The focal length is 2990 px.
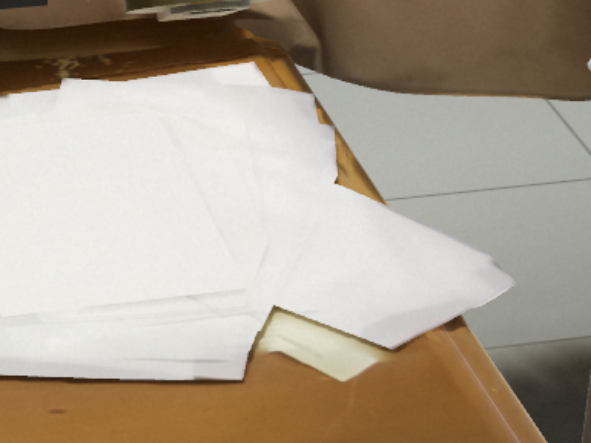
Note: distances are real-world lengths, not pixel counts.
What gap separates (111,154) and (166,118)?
0.266 ft

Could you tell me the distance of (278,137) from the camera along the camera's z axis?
2.382 meters

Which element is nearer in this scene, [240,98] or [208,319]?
[208,319]

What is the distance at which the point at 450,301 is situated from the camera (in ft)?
7.145

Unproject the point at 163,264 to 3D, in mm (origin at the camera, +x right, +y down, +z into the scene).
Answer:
(-96, 31, 2174)

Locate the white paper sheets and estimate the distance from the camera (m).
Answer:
[114, 224], 2.223 m

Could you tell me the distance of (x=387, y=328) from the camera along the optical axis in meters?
2.133

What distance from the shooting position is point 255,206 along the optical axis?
227.4cm

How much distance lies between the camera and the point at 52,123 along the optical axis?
2366mm

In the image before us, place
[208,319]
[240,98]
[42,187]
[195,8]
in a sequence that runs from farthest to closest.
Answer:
[240,98]
[42,187]
[208,319]
[195,8]

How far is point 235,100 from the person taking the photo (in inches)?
95.83

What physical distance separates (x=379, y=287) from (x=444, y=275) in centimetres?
5.4

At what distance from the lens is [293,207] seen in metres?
2.280

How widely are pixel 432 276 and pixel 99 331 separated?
0.264 m

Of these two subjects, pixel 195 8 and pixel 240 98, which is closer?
pixel 195 8

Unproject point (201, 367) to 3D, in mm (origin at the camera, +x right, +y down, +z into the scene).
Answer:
(-65, 101, 2072)

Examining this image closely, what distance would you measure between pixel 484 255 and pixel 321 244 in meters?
0.123

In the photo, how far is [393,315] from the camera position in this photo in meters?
2.153
